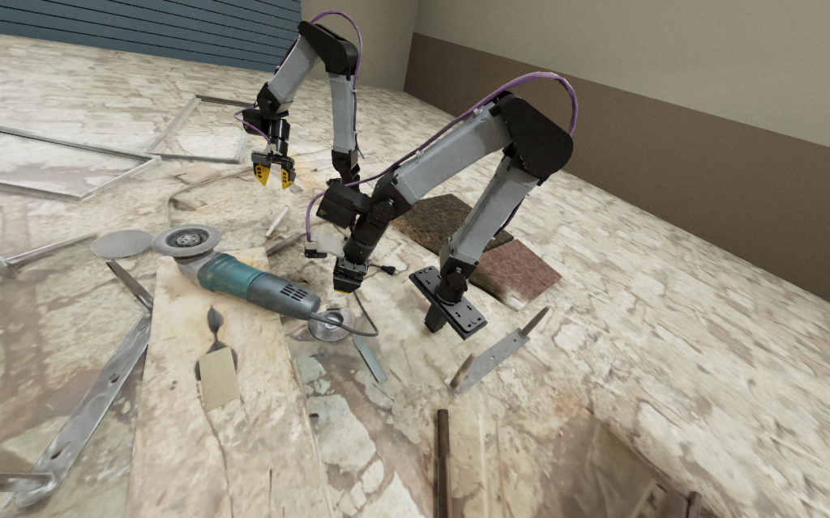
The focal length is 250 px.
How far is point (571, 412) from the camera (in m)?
0.599
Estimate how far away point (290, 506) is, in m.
0.284
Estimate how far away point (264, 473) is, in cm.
30.0
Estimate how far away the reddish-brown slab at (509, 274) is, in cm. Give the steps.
True span: about 25.1 cm
Edges: (483, 252), (536, 297)
Span in pixels = sqrt((536 - 483)^2 + (297 - 252)^2) = 70 px
Depth = focal length * true span / span in pixels = 250 * 25.1 / 70 = 89.6 cm
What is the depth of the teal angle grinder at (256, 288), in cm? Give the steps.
True span: about 5.9 cm
Edges: (252, 303), (263, 271)
Span in pixels = sqrt((263 - 252)^2 + (303 - 271)^2) = 34 px
Depth = focal length * true span / span in pixels = 250 * 5.9 / 34 = 43.4 cm
